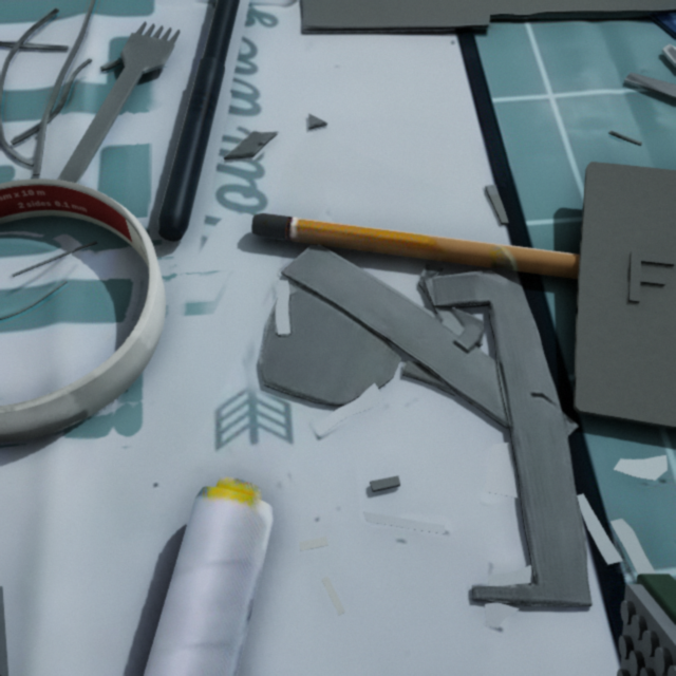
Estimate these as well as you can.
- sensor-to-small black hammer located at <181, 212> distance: 10.5 inches.
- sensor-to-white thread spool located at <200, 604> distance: 7.6 inches.
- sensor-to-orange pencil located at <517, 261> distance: 10.3 inches.
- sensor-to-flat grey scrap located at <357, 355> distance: 9.7 inches.
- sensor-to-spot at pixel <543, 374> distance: 9.6 inches.
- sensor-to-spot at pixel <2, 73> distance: 12.3 inches.
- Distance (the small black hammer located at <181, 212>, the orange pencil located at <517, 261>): 4.4 inches.
